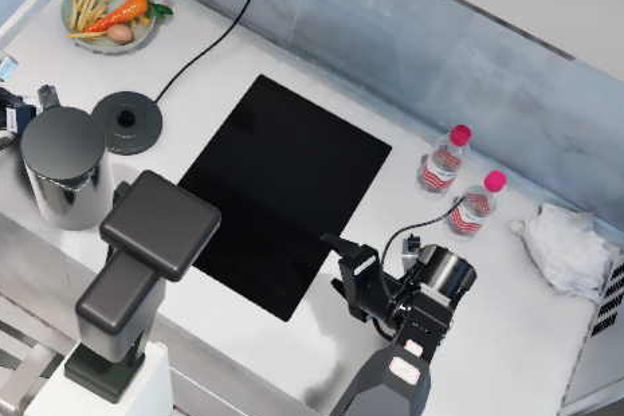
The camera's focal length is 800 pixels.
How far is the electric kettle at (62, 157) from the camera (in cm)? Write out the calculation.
Physical size ~ 13.0 cm
Edges: (26, 170), (105, 144)
Apparent size = sqrt((105 - 26)**2 + (170 - 144)**2) = 83 px
Depth = focal length * physical size / apparent size = 800 * 13.0 / 83 = 125.3 cm
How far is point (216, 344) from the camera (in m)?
1.387
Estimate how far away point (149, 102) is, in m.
1.581
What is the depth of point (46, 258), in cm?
163.0
